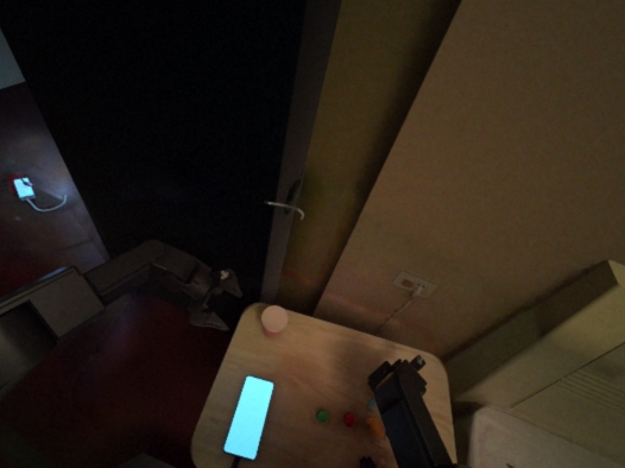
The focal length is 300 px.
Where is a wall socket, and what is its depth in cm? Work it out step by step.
Pixel: (415, 285)
Edges: (394, 277), (430, 293)
Apparent size = √((430 - 394)² + (293 - 277)²) = 39 px
Physical size ≈ 11.8 cm
Depth = focal length · physical size / apparent size = 300 · 11.8 / 39 = 90.8 cm
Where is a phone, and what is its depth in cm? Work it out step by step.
Pixel: (256, 408)
Edges: (234, 413), (264, 422)
Apparent size = √((264 - 234)² + (422 - 413)²) = 31 px
Physical size ≈ 7.2 cm
Depth = focal length · physical size / apparent size = 300 · 7.2 / 31 = 69.7 cm
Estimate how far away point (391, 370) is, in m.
0.620
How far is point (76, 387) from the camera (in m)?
1.216
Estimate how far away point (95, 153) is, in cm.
91.6
